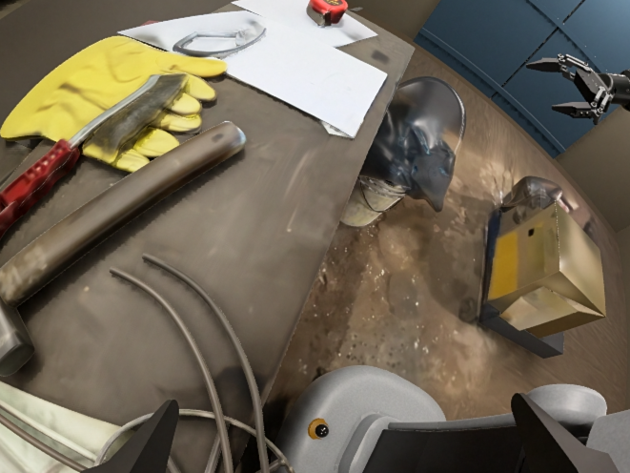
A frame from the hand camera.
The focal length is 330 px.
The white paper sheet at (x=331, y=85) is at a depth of forty-two centimetres.
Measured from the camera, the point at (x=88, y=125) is twenty-five centimetres away.
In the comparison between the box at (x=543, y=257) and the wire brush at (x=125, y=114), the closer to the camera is the wire brush.
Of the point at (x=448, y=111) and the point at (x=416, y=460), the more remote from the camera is the point at (x=448, y=111).
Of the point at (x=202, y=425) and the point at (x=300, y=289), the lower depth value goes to the point at (x=202, y=425).
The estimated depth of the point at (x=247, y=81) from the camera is thirty-seven centimetres.
